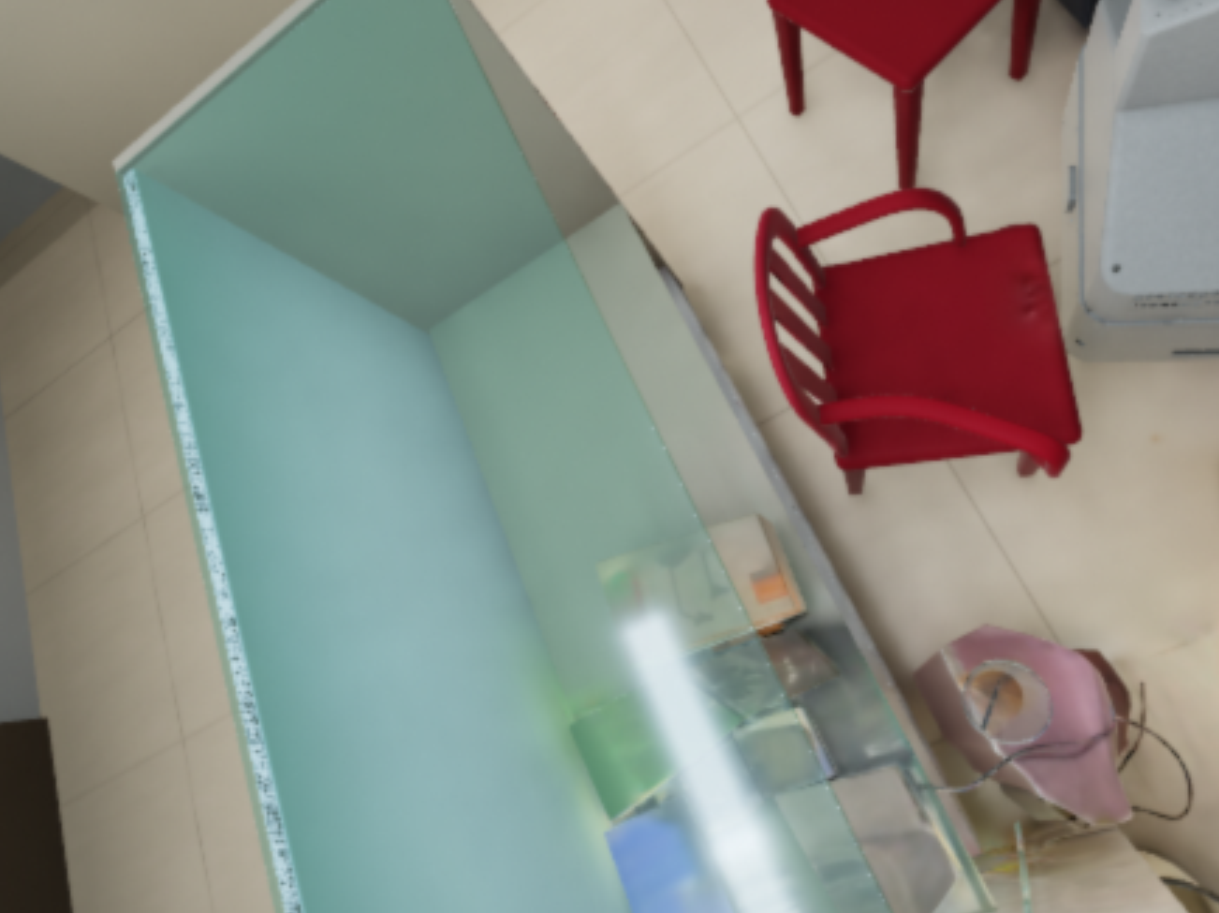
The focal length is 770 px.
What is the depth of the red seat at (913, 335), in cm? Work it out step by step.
Actual size ≈ 38.6 cm
Edge pixels: (893, 191), (932, 460)
Size in pixels = √((932 - 893)² + (460 - 191)²) = 272 px
Depth = focal length × actual size / size in pixels = 770 × 38.6 / 272 = 109.3 cm
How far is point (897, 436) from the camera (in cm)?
114.7
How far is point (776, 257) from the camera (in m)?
1.03
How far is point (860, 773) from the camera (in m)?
1.01
